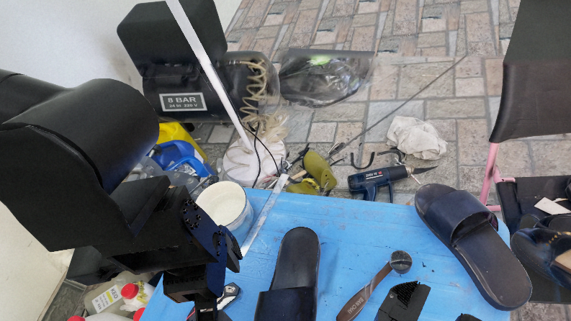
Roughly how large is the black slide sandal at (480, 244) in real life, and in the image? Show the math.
Actual size ≈ 28.0 cm
Edges: (431, 183), (526, 302)
Apparent size = sqrt((526 - 431)^2 + (302 - 183)^2) = 152 px
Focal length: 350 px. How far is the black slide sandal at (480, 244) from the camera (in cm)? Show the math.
Depth = focal length * actual size / apparent size = 350 * 28.0 / 152 = 64.5 cm
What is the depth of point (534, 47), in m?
0.735
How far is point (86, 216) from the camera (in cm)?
24.9
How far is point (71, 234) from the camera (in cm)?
25.8
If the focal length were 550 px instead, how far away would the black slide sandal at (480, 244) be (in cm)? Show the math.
Depth = focal length * actual size / apparent size = 550 * 28.0 / 152 = 101.3 cm
